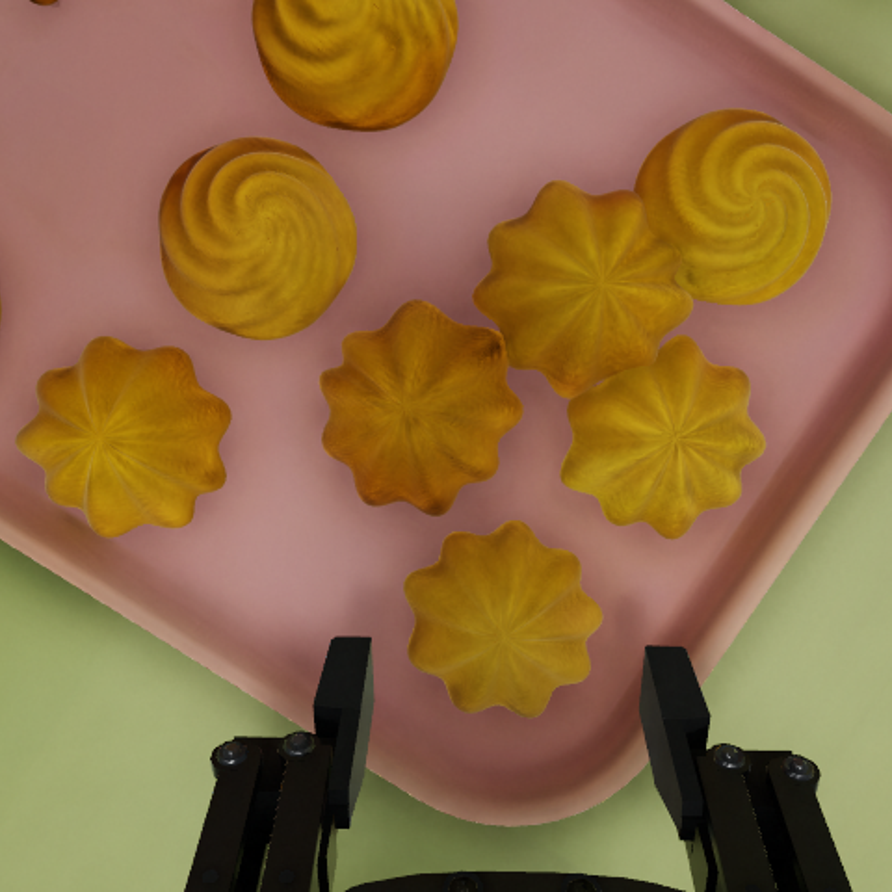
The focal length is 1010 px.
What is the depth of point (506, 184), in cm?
21.2
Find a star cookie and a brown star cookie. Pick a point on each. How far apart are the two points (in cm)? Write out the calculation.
Star cookie: pixel (112, 441), depth ~ 20.1 cm
Brown star cookie: pixel (443, 393), depth ~ 20.1 cm
Difference across the image ~ 6.7 cm
Depth difference = 20.1 - 20.1 = 0.0 cm
Total distance = sqrt(difference across the image**2 + depth difference**2) = sqrt(6.7**2 + 0.0**2) = 6.7 cm
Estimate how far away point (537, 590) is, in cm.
20.8
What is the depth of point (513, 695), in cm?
21.1
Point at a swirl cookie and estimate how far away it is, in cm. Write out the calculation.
Location: (262, 268)
Edges: (257, 136), (257, 340)
Apparent size = 340 - 136 = 204 px
Physical size ~ 4.2 cm
Distance from the camera = focal length * physical size / apparent size = 1010 * 4.2 / 204 = 20.8 cm
